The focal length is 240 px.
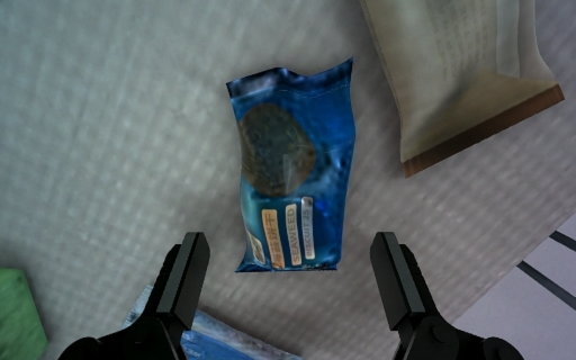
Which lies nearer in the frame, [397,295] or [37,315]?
[397,295]

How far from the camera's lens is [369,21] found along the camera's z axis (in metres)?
0.10

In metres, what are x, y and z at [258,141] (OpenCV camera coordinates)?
(-0.013, -0.017, 0.106)

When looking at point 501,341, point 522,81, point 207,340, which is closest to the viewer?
point 501,341

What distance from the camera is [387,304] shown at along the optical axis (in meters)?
0.10

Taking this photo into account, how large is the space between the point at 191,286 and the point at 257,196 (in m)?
0.05

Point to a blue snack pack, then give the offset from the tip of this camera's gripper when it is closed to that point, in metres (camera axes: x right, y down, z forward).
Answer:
(304,208), offset (0.007, -0.014, -0.016)

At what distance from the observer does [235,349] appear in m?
0.16

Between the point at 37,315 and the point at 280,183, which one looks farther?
the point at 37,315

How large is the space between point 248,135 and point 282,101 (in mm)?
22

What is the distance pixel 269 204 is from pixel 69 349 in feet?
0.27

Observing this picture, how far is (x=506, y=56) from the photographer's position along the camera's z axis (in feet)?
0.30

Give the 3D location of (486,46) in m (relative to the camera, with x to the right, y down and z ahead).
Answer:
(0.072, -0.049, 0.087)

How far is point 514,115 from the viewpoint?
0.359 feet

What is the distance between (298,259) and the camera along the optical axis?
12.0 cm

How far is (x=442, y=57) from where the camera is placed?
0.09 meters

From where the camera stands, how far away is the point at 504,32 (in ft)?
0.28
